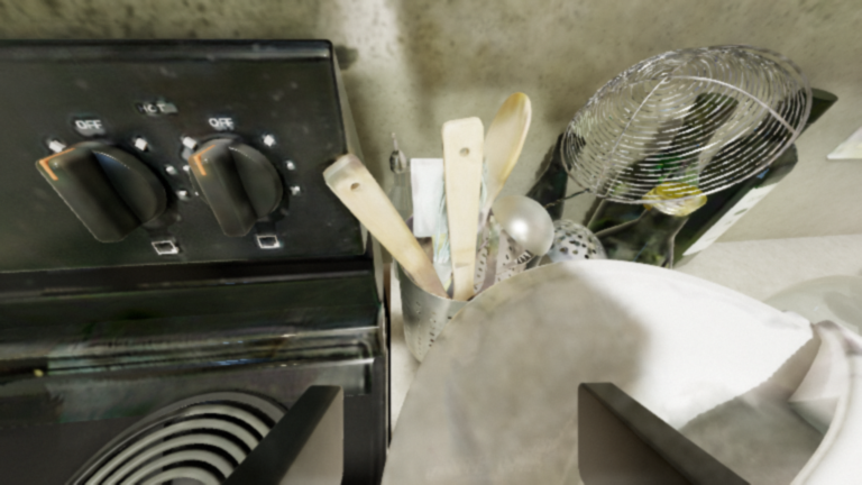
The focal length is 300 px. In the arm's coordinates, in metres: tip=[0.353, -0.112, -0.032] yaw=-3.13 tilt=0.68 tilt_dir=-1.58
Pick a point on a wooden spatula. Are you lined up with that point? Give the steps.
Wooden spatula: pixel (455, 162)
Going straight down, the gripper lands at: (443, 454)
Error right in the image ≈ 0.011 m
Error up in the image ≈ 0.159 m
Image right, in the arm's axes = (cos(yaw), sin(yaw)) = (cos(-3.13), sin(-3.13)) = (-1.000, -0.012)
Image up, in the arm's axes = (-sin(yaw), cos(yaw)) = (0.012, -1.000)
Move = error right × image right + error up × image up = 0.011 × (-1.000, -0.012) + 0.159 × (0.012, -1.000) = (-0.009, -0.159) m
Goal = tip + move = (0.353, -0.112) + (-0.009, -0.159) = (0.344, -0.271) m
Distance to move = √((-0.009)² + (-0.159)²) = 0.159 m
Lined up (within 0.02 m)? 0.159 ≥ 0.02, so no
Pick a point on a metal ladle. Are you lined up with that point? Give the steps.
Metal ladle: pixel (515, 222)
Going straight down, the gripper lands at: (443, 454)
Error right in the image ≈ 0.057 m
Error up in the image ≈ 0.138 m
Image right, in the arm's axes = (cos(yaw), sin(yaw)) = (cos(-3.13), sin(-3.13)) = (-1.000, -0.012)
Image up, in the arm's axes = (-sin(yaw), cos(yaw)) = (0.012, -1.000)
Move = error right × image right + error up × image up = 0.057 × (-1.000, -0.012) + 0.138 × (0.012, -1.000) = (-0.055, -0.139) m
Goal = tip + move = (0.353, -0.112) + (-0.055, -0.139) = (0.298, -0.251) m
Distance to move = √((-0.055)² + (-0.139)²) = 0.149 m
Lined up (within 0.02 m)? 0.149 ≥ 0.02, so no
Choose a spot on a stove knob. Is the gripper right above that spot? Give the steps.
Stove knob: pixel (240, 180)
Going straight down, the gripper lands at: (443, 454)
Error right in the image ≈ -0.120 m
Error up in the image ≈ 0.132 m
Image right, in the arm's axes = (cos(yaw), sin(yaw)) = (cos(-3.13), sin(-3.13)) = (-1.000, -0.012)
Image up, in the arm's axes = (-sin(yaw), cos(yaw)) = (0.012, -1.000)
Move = error right × image right + error up × image up = -0.120 × (-1.000, -0.012) + 0.132 × (0.012, -1.000) = (0.122, -0.131) m
Goal = tip + move = (0.353, -0.112) + (0.122, -0.131) = (0.475, -0.243) m
Distance to move = √(0.122² + (-0.131)²) = 0.179 m
Lined up (within 0.02 m)? 0.179 ≥ 0.02, so no
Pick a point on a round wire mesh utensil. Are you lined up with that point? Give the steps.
Round wire mesh utensil: pixel (685, 51)
Going straight down, the gripper lands at: (443, 454)
Error right in the image ≈ 0.170 m
Error up in the image ≈ 0.224 m
Image right, in the arm's axes = (cos(yaw), sin(yaw)) = (cos(-3.13), sin(-3.13)) = (-1.000, -0.012)
Image up, in the arm's axes = (-sin(yaw), cos(yaw)) = (0.012, -1.000)
Move = error right × image right + error up × image up = 0.170 × (-1.000, -0.012) + 0.224 × (0.012, -1.000) = (-0.167, -0.226) m
Goal = tip + move = (0.353, -0.112) + (-0.167, -0.226) = (0.186, -0.338) m
Distance to move = √((-0.167)² + (-0.226)²) = 0.281 m
Lined up (within 0.02 m)? 0.281 ≥ 0.02, so no
